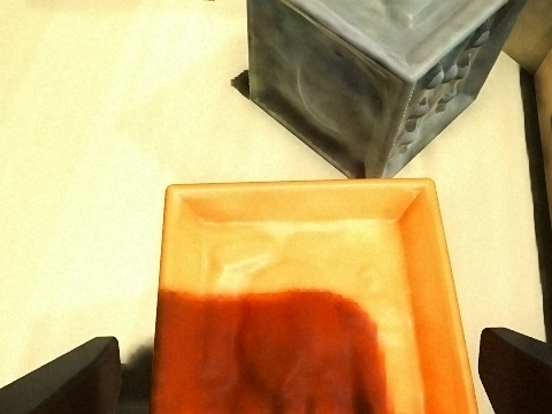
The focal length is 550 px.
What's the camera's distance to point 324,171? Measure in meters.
0.174

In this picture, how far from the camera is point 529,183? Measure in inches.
6.8

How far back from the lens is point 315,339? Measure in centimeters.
9.7

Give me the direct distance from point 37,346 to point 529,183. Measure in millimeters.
151

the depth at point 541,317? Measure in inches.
6.0

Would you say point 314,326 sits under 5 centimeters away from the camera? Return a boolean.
False

